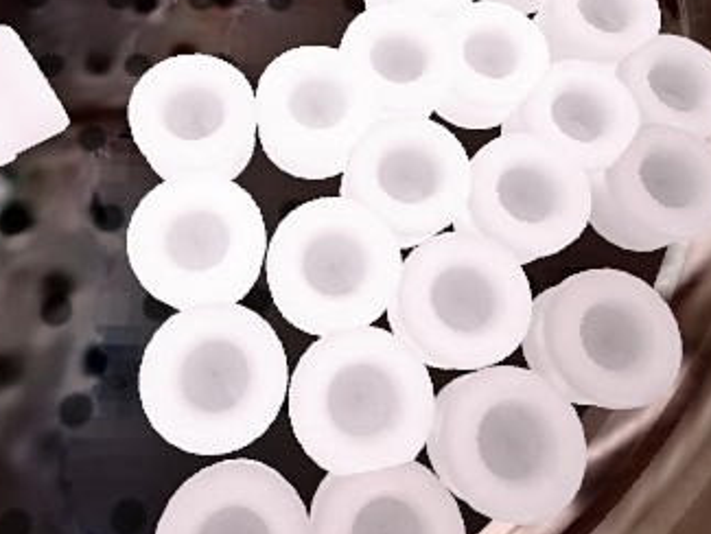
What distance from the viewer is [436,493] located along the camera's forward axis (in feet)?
0.34

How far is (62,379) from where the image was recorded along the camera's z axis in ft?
0.37

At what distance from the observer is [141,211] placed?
0.10 metres

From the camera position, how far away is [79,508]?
110 millimetres

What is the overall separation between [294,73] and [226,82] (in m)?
0.01

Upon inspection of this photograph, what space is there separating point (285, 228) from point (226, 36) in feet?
0.18

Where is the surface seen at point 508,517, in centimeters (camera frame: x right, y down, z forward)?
(2.3, 3.7, 10.5)

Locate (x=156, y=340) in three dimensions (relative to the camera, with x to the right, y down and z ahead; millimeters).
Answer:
(-33, 11, 101)

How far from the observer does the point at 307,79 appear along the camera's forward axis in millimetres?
117

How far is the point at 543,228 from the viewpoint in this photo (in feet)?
0.38

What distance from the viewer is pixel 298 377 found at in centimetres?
10.4

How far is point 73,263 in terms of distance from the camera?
117mm

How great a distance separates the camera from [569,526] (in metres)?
0.11

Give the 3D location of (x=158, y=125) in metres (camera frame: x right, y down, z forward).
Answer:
(-0.037, -0.027, 0.108)

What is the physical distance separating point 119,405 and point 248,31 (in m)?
0.08

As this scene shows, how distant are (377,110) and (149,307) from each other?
58 millimetres
